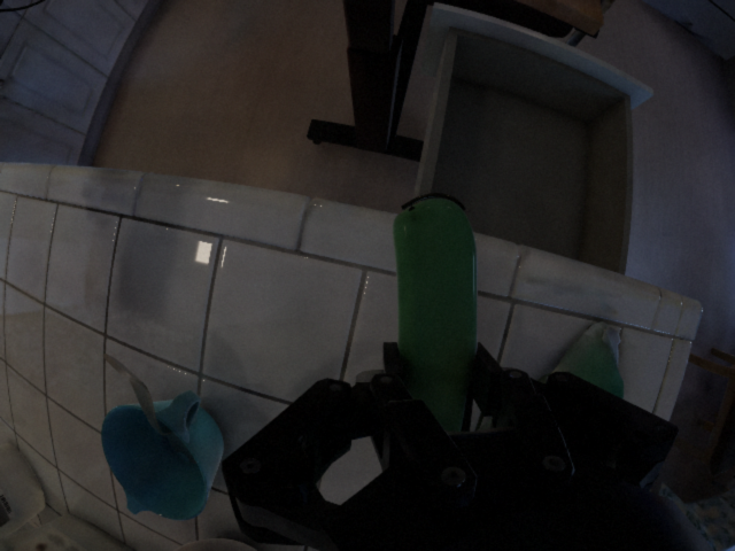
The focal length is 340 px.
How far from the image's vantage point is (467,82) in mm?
411

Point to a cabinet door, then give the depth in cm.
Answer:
(55,78), 78.2 cm

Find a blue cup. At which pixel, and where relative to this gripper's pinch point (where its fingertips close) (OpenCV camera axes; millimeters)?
(173, 484), offset (-193, 131, 44)

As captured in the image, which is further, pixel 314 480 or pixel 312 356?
pixel 312 356

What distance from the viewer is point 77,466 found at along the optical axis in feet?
0.819

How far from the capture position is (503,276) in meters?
0.230

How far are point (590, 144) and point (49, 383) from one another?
2.552 ft

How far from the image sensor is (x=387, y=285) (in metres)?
0.235

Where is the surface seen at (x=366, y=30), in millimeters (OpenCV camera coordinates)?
(-1, -409, 461)

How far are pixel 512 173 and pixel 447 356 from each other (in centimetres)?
35.5

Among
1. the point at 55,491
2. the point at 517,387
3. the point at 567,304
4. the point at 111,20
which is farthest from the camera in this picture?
the point at 111,20

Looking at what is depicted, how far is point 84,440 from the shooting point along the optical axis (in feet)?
0.814

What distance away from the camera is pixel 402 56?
101.6 cm

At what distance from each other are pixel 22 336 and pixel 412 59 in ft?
4.176

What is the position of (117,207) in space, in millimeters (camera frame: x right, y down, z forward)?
(-225, -62, 242)

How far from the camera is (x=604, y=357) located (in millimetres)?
216

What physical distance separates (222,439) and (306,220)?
18.9cm

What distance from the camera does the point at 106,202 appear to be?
24.2cm

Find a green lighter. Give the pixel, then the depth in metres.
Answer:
[420,247], 0.142 metres

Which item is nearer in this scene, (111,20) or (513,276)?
(513,276)
